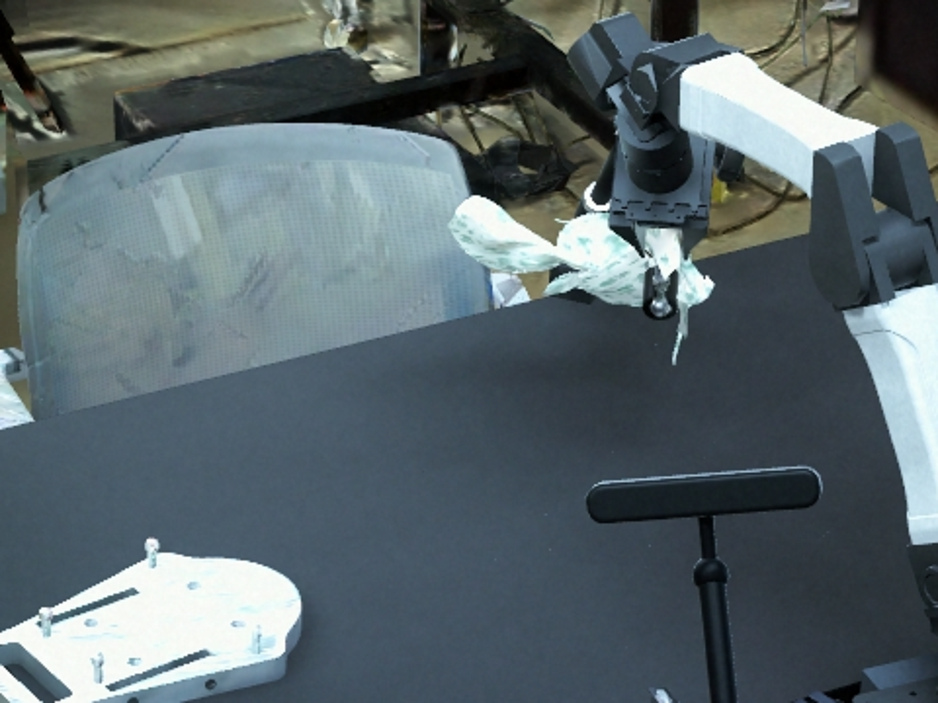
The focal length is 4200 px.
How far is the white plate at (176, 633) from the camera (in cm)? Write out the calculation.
Actual size ≈ 22.5 cm
Edges: (25, 620), (300, 620)
Apparent size = 300 - 25 = 275 px
Depth = focal length · actual size / apparent size = 4200 · 22.5 / 275 = 343.6 cm
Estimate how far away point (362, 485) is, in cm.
370.3
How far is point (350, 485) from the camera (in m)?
3.703
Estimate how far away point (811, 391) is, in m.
3.869
